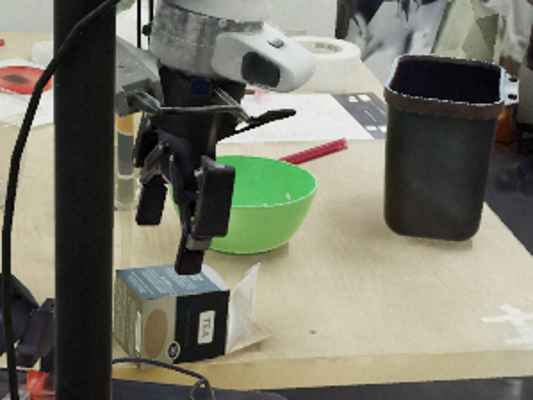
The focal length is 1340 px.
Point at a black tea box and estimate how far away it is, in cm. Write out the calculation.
Position in the image: (147, 315)
Edges: (114, 315), (254, 312)
Size in the image = sqrt((254 - 114)^2 + (315 - 312)^2) = 140 px
Real size ≈ 12.5 cm
Distance from the camera = focal length * real size / size in the image = 1340 * 12.5 / 140 = 119.6 cm
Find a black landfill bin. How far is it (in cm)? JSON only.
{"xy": [425, 197], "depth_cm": 142.3}
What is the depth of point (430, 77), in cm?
155.7
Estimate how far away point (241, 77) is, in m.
1.04
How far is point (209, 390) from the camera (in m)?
1.03
